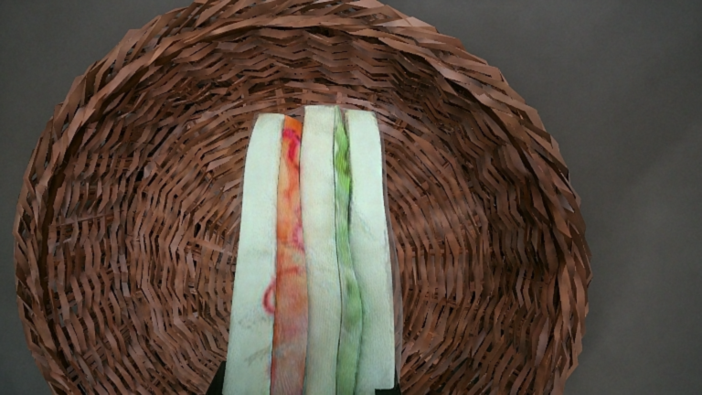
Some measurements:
### 0.08 m: is the sandwich at <311, 299> farther than that from the camera?
yes

### So how far is the sandwich at <311, 299> from the point at <458, 357>? [m]
0.179

### Estimate the distance between the camera and the point at <458, 357>. [m]
0.298

### Measure how far the point at <168, 40> and the point at <127, 172> are from each other. [m]
0.092

### Give me the range from the camera to the point at <119, 343>. [m]
0.307

### Which one is farther, camera-wise: the point at <545, 340> or the point at <127, 172>?
point at <127, 172>

### The point at <589, 144> nearer to the lens than the point at <168, 40>?
no

### What's the z-distance of the point at <648, 72> from the camera? [m]
0.272

